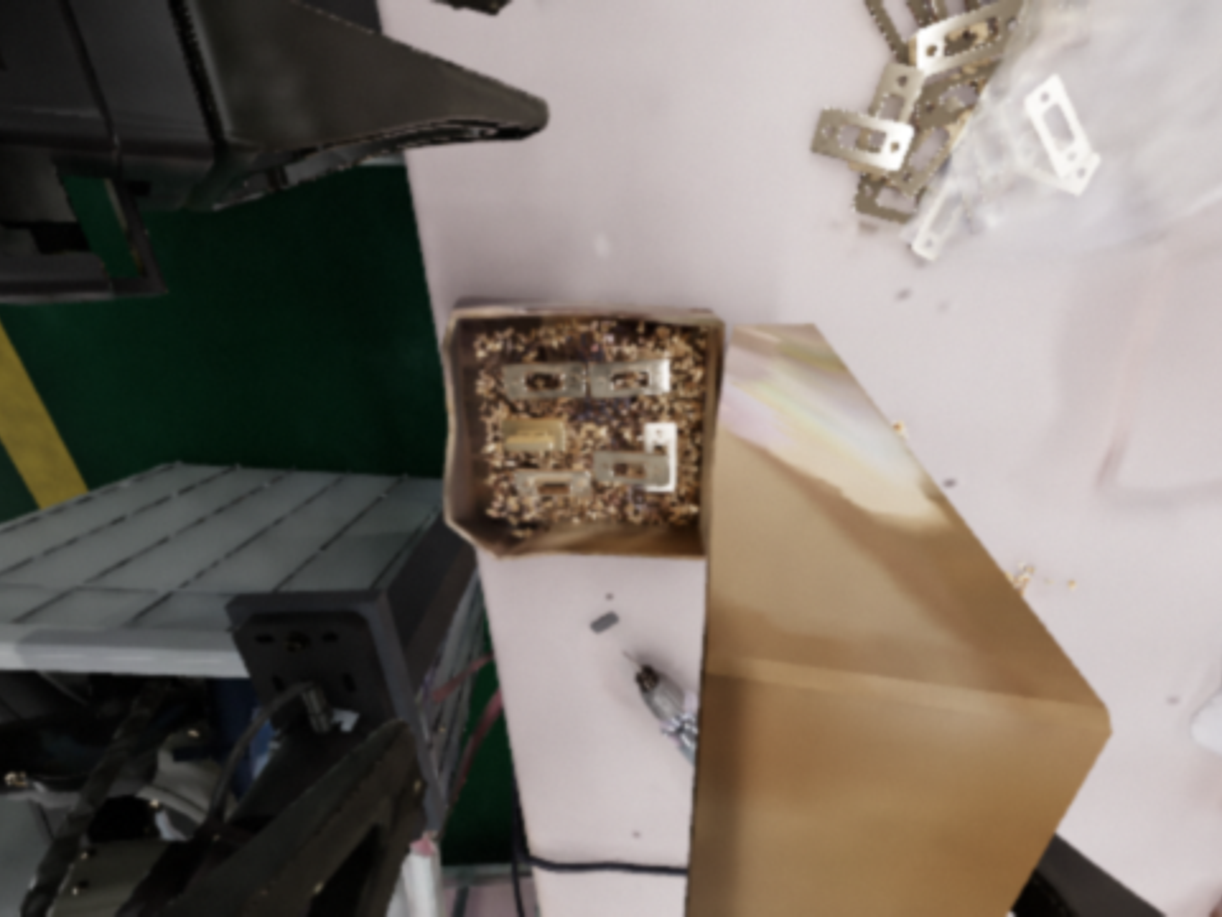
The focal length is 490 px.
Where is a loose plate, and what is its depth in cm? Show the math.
Pixel: (571, 385)
Opposite edges: (504, 380), (584, 380)
Apparent span = 584 - 504 = 80 px
Physical span: about 3.8 cm
Distance = focal length * physical span / apparent span = 490 * 3.8 / 80 = 23.3 cm
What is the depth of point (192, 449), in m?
1.046
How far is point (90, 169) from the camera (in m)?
0.064
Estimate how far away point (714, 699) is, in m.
0.045
